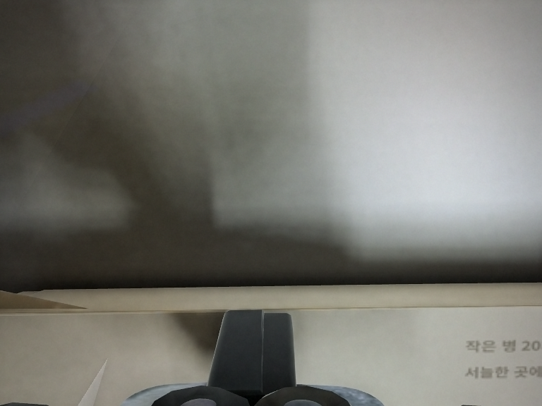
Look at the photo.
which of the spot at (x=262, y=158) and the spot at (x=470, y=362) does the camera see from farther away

spot at (x=262, y=158)

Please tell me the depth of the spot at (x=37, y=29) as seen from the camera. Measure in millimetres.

151

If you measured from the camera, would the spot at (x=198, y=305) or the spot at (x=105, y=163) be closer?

spot at (x=198, y=305)

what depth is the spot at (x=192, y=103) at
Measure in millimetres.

153

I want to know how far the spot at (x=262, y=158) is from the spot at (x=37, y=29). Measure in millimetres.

62

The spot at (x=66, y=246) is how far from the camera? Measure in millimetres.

159

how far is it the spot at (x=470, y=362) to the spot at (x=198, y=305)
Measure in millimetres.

58

